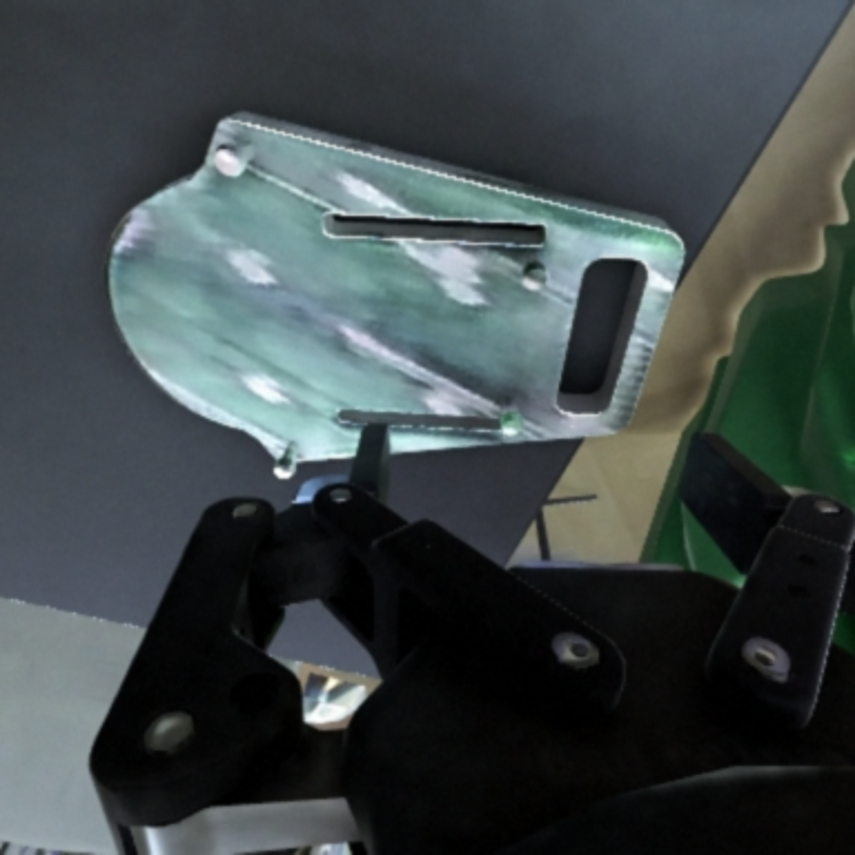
Prompt: Find how much pixel (364, 199) is above or below the end effector axis, per the wrist camera. In centimetres, please.
Response: Should be 6.7 centimeters up.

Prompt: Figure out if the end effector must move up or down in its own image frame to point at pixel (738, 23).
Response: Head up to aim at pixel (738, 23).

Prompt: distance from fingertips to the flat plate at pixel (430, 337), in centimetres?
Response: 12.4 centimeters away.

Prompt: Measured only along the gripper's pointing direction, how far away from the fingertips is pixel (364, 199), in centimetres?
Response: About 10.6 centimeters, forward only.

